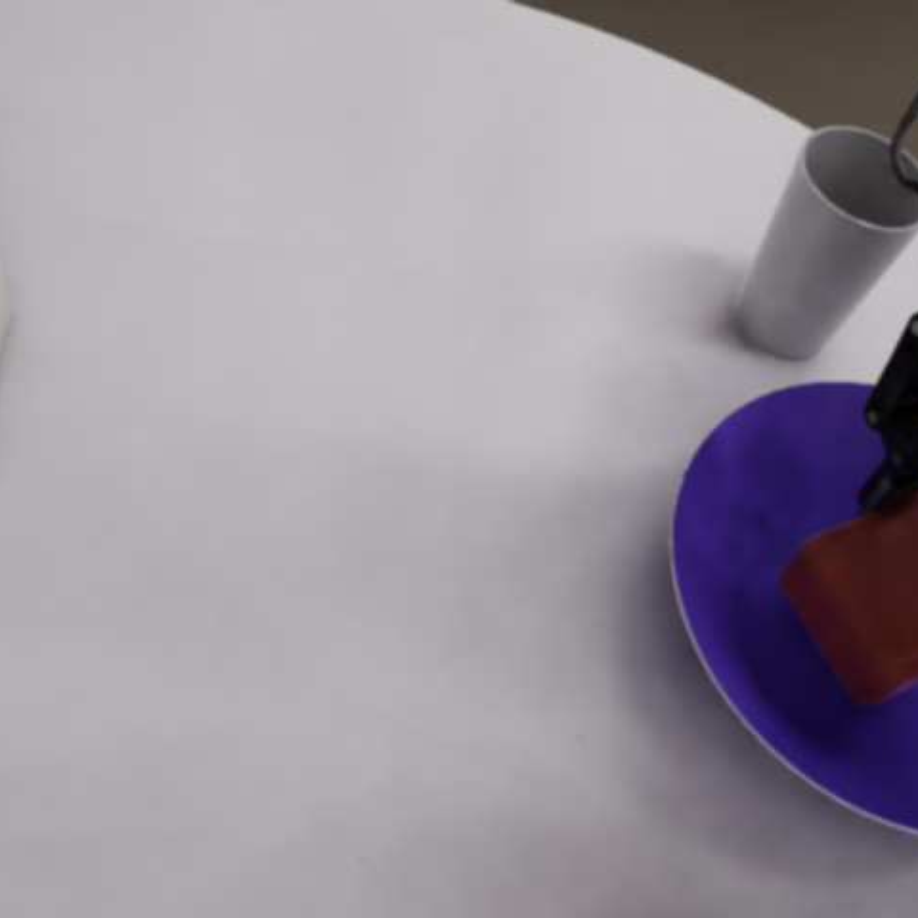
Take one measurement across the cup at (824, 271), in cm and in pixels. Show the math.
Physical span ≈ 11.4 cm
Edges: (786, 361), (882, 138)
Span in pixels = √((882 - 786)² + (361 - 138)²) = 243 px
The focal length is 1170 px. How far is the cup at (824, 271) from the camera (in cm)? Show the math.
Distance = focal length × physical span / span in pixels = 1170 × 11.4 / 243 = 54.9 cm
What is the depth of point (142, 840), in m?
0.39
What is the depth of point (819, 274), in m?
0.54
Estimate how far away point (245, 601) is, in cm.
44.5
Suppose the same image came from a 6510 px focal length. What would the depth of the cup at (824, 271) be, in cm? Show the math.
Distance = focal length × physical span / span in pixels = 6510 × 11.4 / 243 = 305.4 cm
